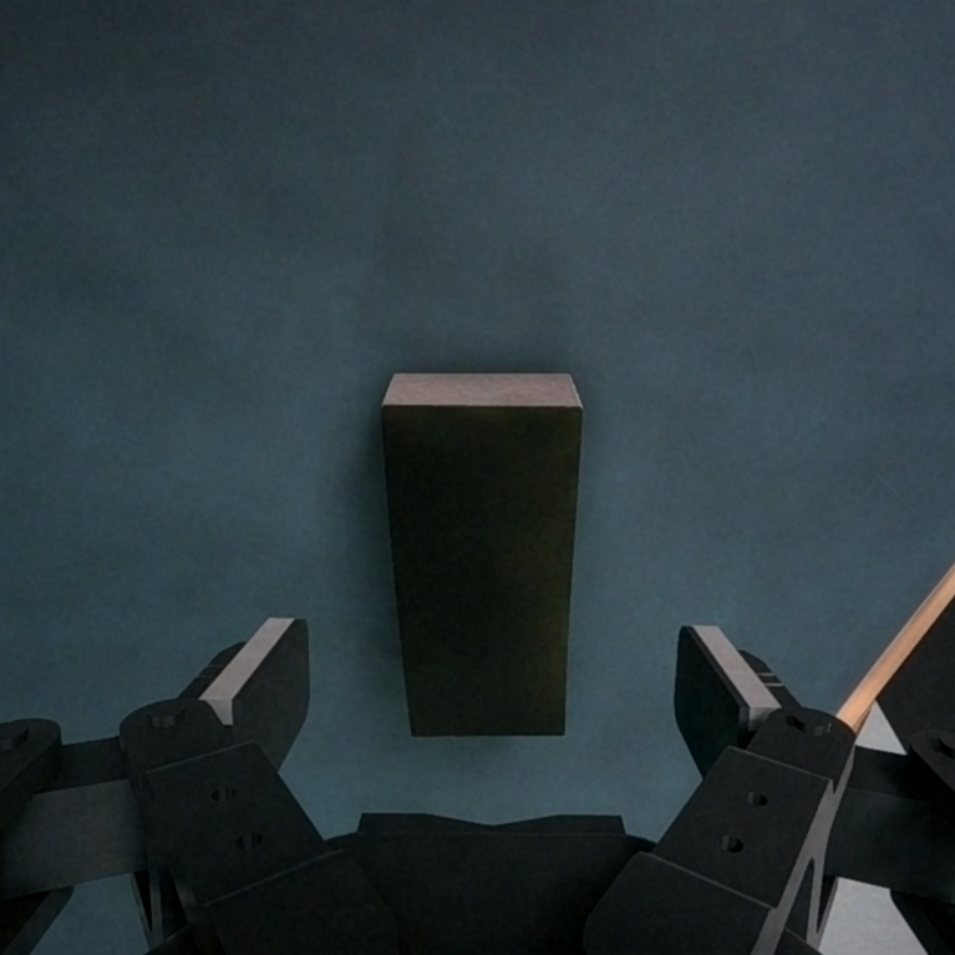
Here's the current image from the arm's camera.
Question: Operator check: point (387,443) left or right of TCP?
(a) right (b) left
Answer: b

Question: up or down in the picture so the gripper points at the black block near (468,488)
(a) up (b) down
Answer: a

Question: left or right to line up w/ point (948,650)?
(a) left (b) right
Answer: b

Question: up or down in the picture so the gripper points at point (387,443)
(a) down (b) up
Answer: b

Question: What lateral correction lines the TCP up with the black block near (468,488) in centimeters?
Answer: 0.6 cm left

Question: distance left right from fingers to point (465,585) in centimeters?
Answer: 0.8 cm left

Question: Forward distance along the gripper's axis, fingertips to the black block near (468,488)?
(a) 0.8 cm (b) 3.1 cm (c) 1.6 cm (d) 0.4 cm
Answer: b

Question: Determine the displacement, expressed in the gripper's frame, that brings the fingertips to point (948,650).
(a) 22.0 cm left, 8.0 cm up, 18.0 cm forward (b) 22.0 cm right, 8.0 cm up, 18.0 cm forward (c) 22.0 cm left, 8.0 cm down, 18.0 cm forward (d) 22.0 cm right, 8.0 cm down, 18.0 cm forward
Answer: d

